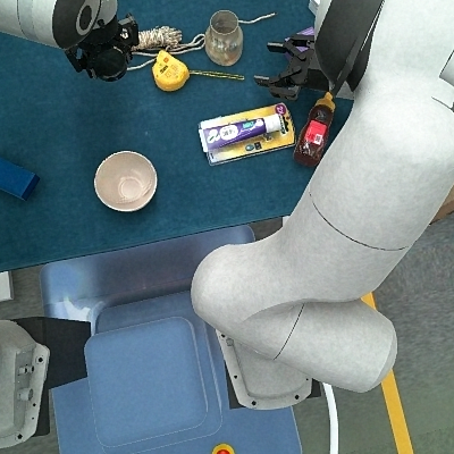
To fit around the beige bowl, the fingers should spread 12.0 cm.
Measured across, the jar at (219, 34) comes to 7.8 cm.
